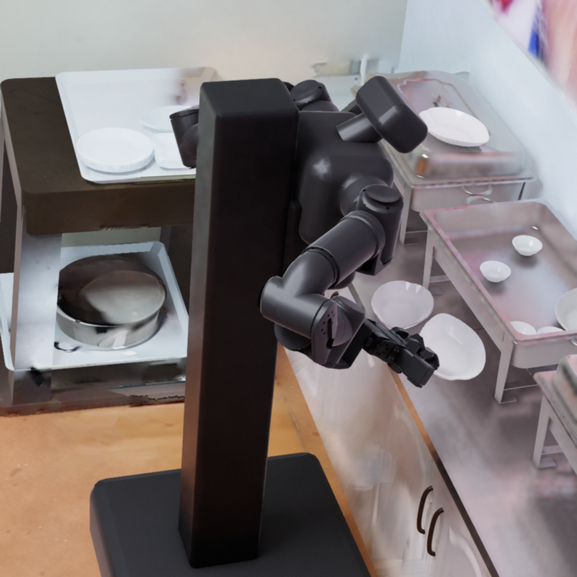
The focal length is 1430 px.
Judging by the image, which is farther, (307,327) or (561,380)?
(561,380)

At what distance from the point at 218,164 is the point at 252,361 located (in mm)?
492

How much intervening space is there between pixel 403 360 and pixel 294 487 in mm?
877

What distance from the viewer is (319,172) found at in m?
2.723

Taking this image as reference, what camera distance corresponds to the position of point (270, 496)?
11.555 feet

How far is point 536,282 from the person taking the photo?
10.681 ft

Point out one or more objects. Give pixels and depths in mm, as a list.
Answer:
- steel chafing dish (555, 420): 2809 mm
- small white bowl (529, 248): 3367 mm

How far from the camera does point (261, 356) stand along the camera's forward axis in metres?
2.990

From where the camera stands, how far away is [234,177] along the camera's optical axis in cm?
271.7

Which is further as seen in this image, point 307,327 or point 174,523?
point 174,523

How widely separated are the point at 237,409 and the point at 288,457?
2.045 feet

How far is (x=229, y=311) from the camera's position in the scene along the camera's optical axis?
2898 mm

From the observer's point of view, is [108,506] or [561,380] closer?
[561,380]

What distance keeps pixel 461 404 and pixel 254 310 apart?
1.687 ft

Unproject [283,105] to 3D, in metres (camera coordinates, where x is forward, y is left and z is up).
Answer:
(2.688, 0.010, 0.345)

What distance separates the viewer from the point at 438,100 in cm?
367.5

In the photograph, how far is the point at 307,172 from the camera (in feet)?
9.004

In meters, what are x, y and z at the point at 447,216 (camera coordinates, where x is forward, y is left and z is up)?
(3.360, -0.375, 0.169)
